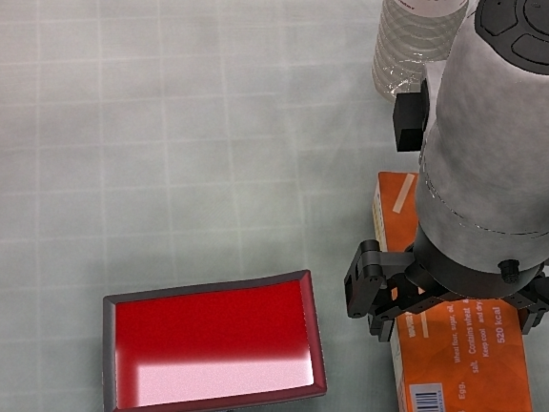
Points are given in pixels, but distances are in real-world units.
**Question:** How far is the spot at pixel column 62, row 290 away from the spot at pixel column 193, row 123?
**Answer:** 16.4 cm

**Question:** Find the depth of the spot at pixel column 148, row 148.
**Answer:** 99.2 cm

**Question:** If I'm looking through this camera, how far away is the spot at pixel column 62, row 290?
**Answer:** 93.3 cm

**Question:** Give me the range from the camera to the spot at pixel column 400, row 380.
**Answer:** 87.5 cm

**Question:** How far from the spot at pixel column 148, row 148 is the spot at pixel column 232, row 237?
**Answer:** 9.7 cm

